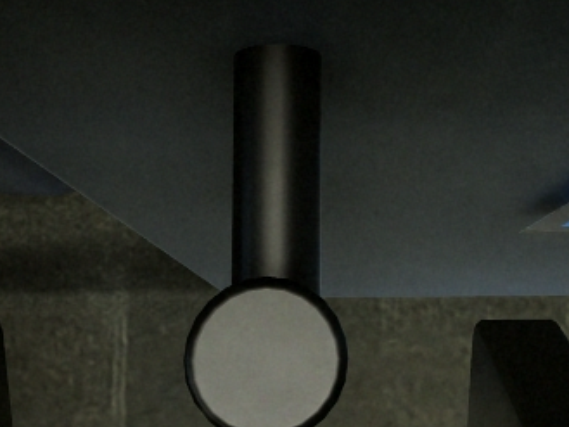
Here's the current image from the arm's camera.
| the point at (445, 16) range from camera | 9.5 cm |
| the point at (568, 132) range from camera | 14.5 cm |
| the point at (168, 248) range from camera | 30.9 cm |
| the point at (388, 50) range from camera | 10.5 cm |
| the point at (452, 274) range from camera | 42.3 cm |
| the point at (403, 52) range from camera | 10.6 cm |
